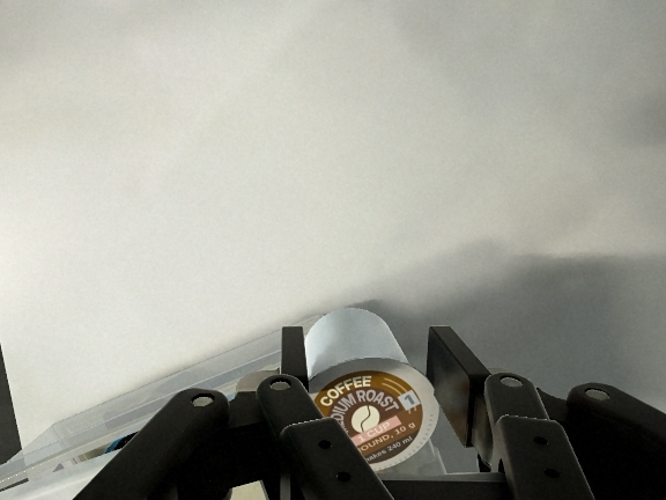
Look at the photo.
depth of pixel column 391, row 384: 16.0 centimeters.
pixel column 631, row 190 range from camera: 41.3 centimeters.
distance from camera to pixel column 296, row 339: 15.0 centimeters.
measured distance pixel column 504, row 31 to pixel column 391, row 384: 31.5 centimeters.
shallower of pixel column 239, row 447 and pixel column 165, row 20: Pixel column 239, row 447.
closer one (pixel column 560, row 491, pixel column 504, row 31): Pixel column 560, row 491.
